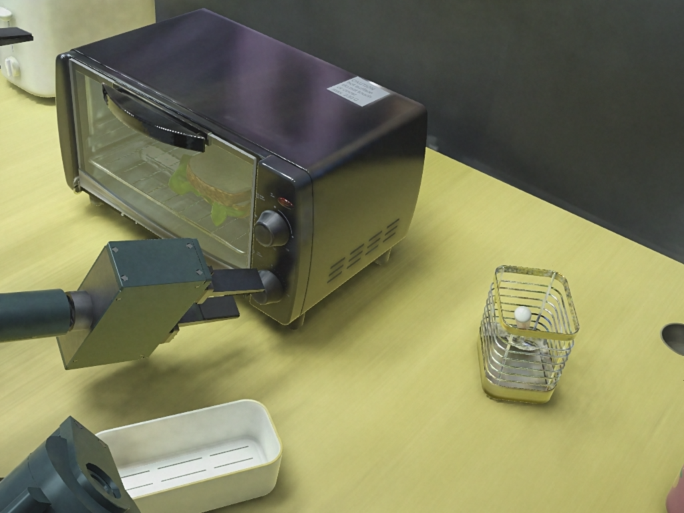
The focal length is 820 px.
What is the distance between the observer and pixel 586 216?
44.81 inches

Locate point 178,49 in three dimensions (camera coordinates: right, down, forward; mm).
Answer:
(-186, -235, 925)

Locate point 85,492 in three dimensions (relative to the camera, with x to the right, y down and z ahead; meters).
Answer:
(-0.103, 0.095, 0.327)

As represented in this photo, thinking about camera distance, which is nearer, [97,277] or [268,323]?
[97,277]

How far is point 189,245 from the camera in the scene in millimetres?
703

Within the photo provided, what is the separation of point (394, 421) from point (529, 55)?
0.60m

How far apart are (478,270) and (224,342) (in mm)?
334

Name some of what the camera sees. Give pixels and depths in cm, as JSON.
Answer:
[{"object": "black toaster oven", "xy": [335, 194], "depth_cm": 79.3}, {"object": "wire utensil basket", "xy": [503, 375], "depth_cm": 85.5}]

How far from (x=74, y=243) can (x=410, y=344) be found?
41.0 cm

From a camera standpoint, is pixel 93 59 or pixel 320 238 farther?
pixel 93 59

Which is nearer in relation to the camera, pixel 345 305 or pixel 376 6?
pixel 345 305

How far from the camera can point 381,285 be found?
37.70 inches

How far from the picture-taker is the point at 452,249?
1030 millimetres

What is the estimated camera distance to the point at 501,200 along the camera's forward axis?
3.724ft

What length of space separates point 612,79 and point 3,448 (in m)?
0.82

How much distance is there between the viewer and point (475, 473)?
2.475ft

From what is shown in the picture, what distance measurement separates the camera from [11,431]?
2.415 feet

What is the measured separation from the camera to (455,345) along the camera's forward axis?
2.921 feet
